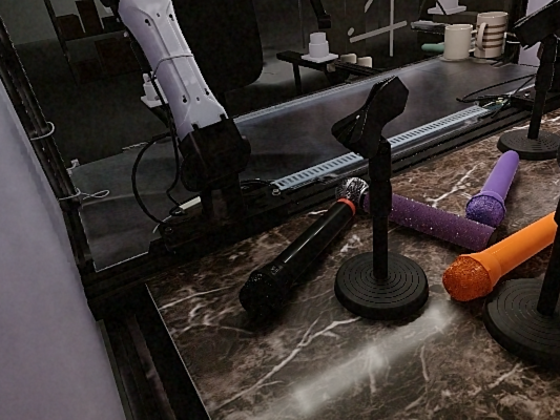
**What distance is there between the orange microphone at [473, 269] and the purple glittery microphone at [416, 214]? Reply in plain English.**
It comes to 5.4 in.

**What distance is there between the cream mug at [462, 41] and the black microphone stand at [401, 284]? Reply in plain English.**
Around 41.8 in.

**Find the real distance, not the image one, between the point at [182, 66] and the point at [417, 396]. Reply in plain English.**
Best guess: 18.5 in.

